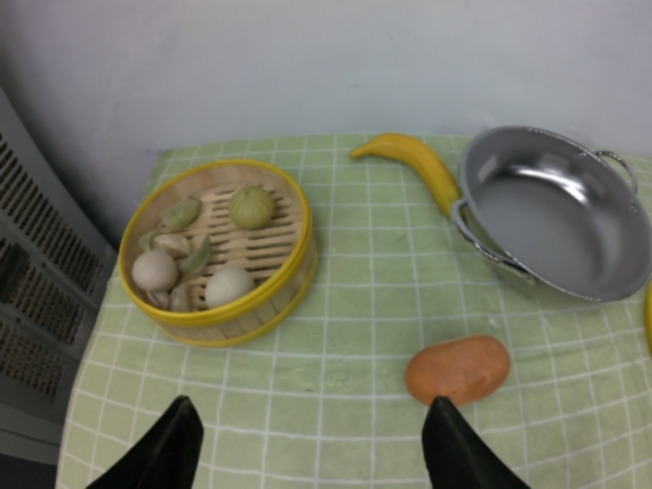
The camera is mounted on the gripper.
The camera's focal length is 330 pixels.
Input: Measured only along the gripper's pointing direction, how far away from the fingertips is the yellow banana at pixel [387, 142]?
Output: 39.8 centimetres
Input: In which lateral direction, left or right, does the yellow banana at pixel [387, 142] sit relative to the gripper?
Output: Right
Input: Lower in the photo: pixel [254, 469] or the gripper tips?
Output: Pixel [254, 469]
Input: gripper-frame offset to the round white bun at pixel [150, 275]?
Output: Left: 17.1 centimetres / down: 5.3 centimetres / forward: 18.9 centimetres
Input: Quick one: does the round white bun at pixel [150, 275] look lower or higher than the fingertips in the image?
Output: Higher
